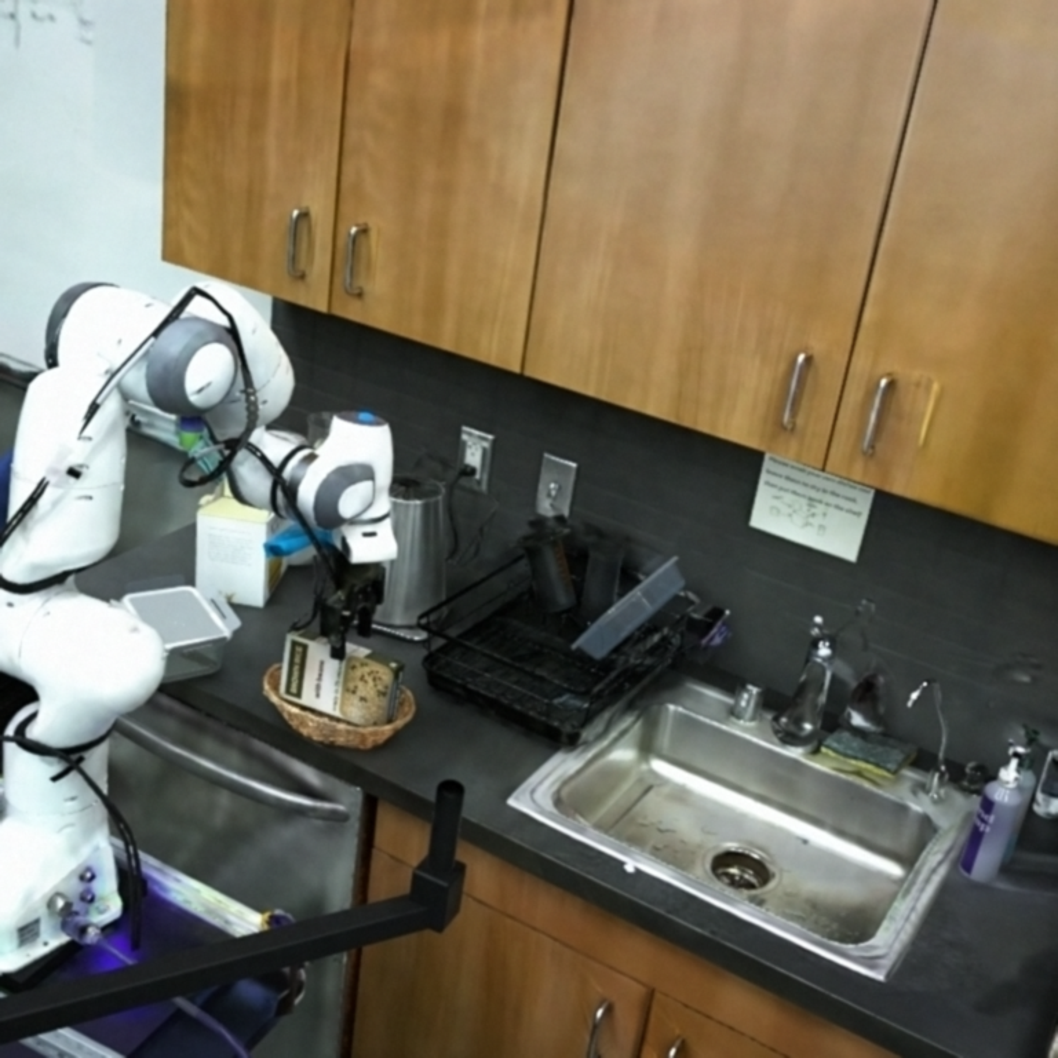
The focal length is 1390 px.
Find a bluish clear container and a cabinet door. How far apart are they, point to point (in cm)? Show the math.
Bluish clear container: pixel (617, 615), depth ≈ 211.1 cm
Cabinet door: pixel (225, 168), depth ≈ 213.6 cm
Offset in the image plane ≈ 91.0 cm
Depth offset = 213.6 − 211.1 = 2.5 cm
Distance = √(offset in the image plane² + depth offset²) = √(91.0² + 2.5²) = 91.0 cm
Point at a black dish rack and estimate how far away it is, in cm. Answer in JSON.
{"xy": [711, 619], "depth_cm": 219.0}
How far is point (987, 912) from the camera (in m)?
1.832
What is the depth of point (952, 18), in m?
1.552
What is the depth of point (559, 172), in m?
1.857
